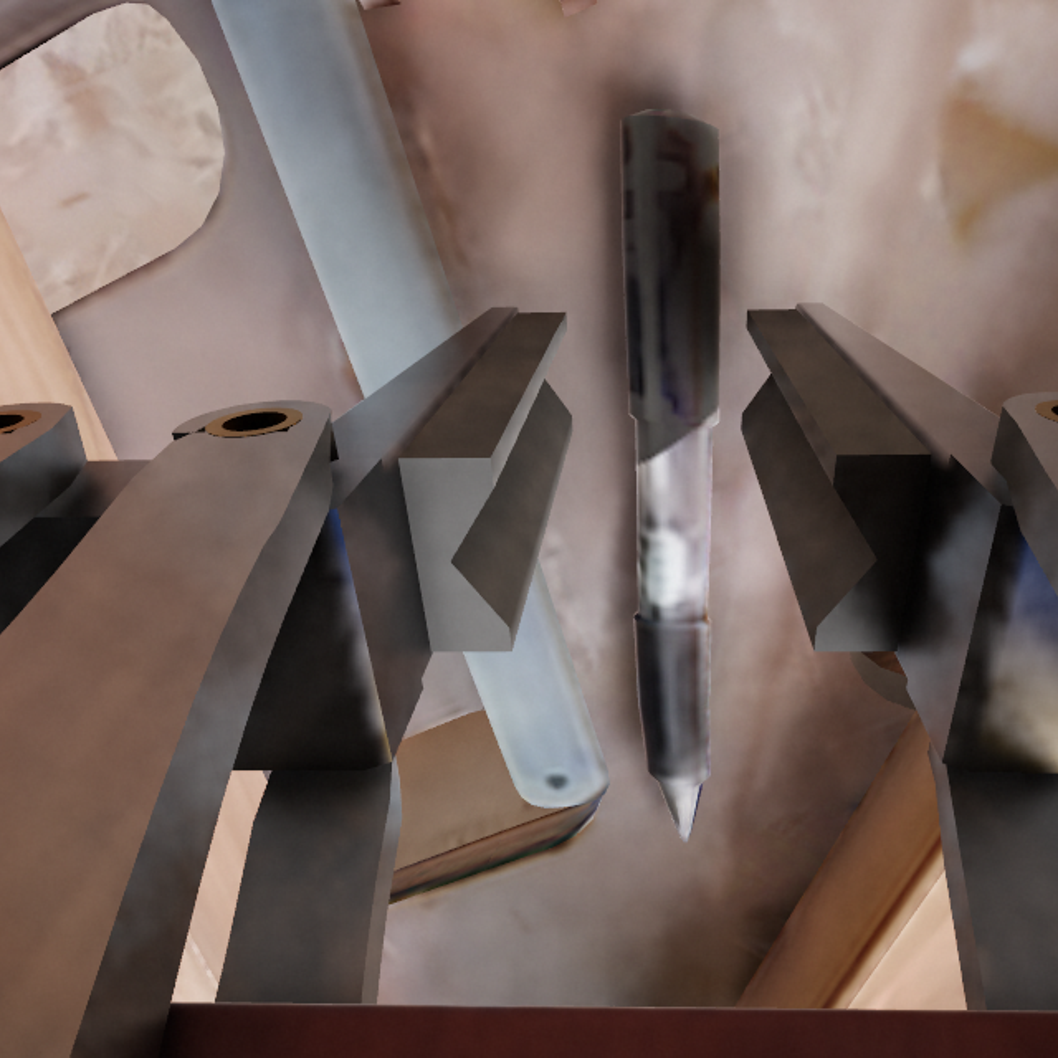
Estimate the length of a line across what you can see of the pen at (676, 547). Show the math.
Actual span ≈ 14.1 cm
Edges: (668, 109), (682, 839)
Apparent span = √((682 - 668)² + (839 - 109)²) = 730 px
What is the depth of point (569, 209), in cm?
12.5
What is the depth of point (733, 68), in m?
0.117
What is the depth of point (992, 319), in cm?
13.0
